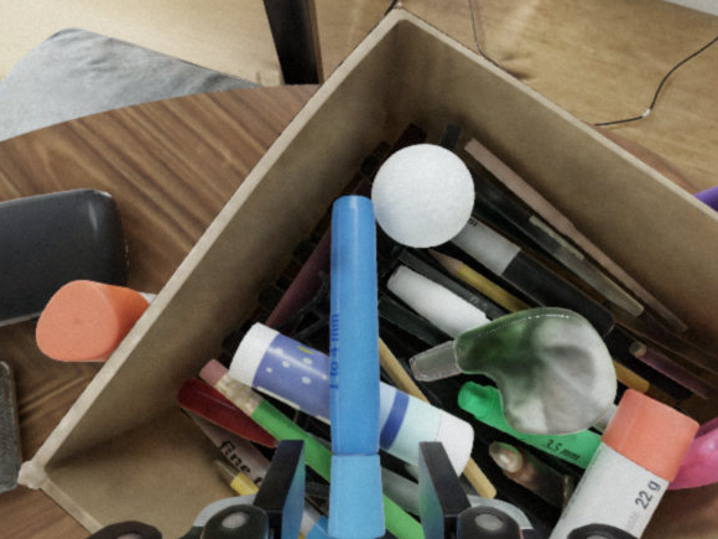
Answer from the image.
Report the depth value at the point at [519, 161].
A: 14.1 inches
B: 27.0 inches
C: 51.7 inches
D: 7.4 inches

D

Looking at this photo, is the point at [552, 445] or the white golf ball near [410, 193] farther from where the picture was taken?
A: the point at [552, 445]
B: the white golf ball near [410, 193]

A

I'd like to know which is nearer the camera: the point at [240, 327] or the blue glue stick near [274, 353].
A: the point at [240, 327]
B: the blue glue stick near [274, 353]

B

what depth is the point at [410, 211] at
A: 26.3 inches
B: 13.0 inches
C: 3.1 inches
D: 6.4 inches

D

